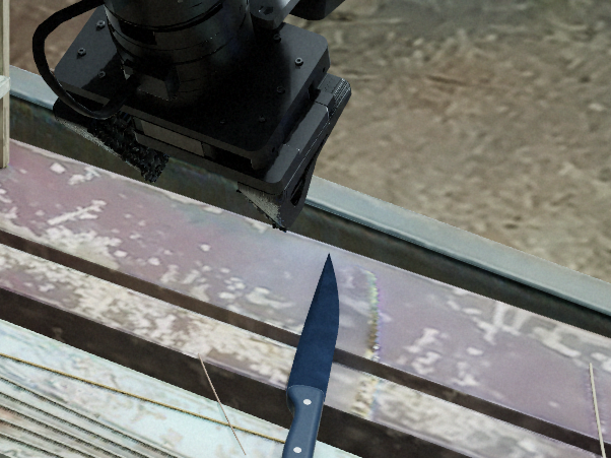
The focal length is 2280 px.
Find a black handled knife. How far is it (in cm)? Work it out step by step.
Position in the image: (311, 348)
Edge pixels: (286, 392), (324, 399)
Span in pixels = sqrt((324 - 286)**2 + (399 - 392)**2) = 39 px
Physical span ~ 2.2 cm
Distance from the camera = focal length * physical span / span in pixels = 2280 * 2.2 / 39 = 128.6 cm
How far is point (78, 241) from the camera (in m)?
1.366
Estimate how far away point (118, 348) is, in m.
1.329
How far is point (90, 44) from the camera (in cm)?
96.8
